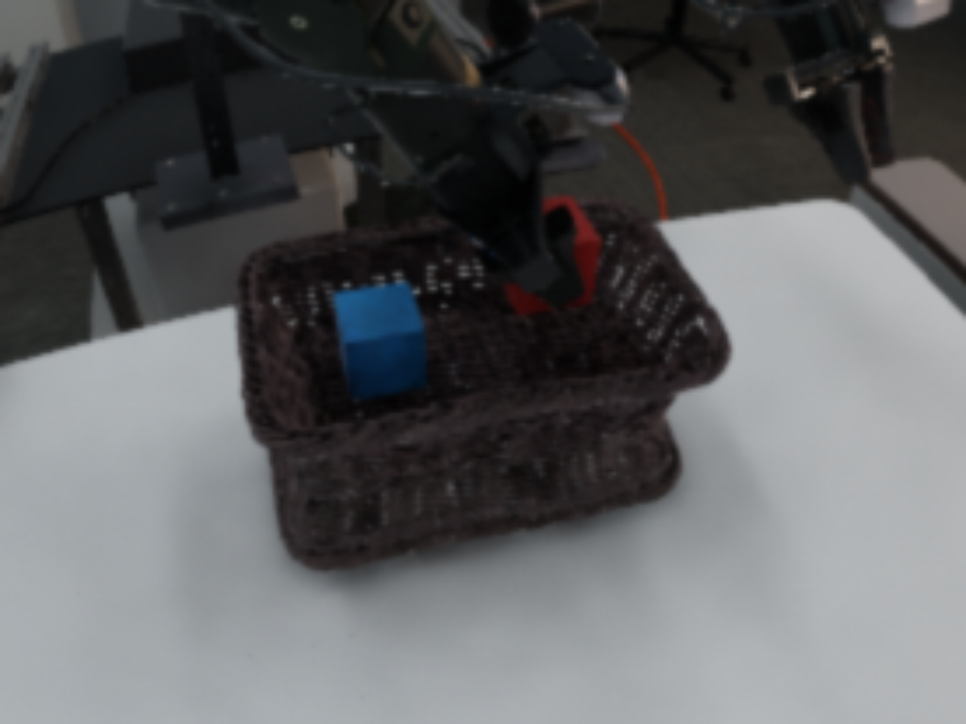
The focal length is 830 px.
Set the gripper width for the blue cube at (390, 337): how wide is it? 2.1 inches
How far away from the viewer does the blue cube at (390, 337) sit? 19.1 inches
